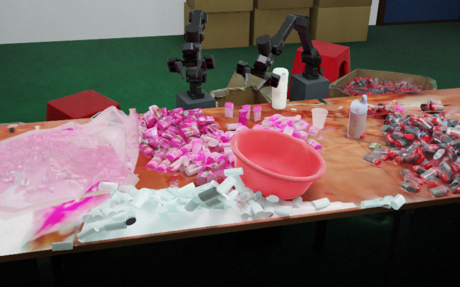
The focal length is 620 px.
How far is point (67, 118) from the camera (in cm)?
317.1
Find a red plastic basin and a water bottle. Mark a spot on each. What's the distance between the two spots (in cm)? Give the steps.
Red plastic basin: at (283, 176), depth ≈ 193.3 cm
Water bottle: at (357, 121), depth ≈ 244.8 cm
Gap in the image plane ≈ 39.1 cm
Depth gap = 244.8 - 193.3 = 51.5 cm
Distance = √(gap in the image plane² + depth gap²) = √(39.1² + 51.5²) = 64.7 cm
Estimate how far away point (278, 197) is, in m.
2.011
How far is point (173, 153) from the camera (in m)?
2.265
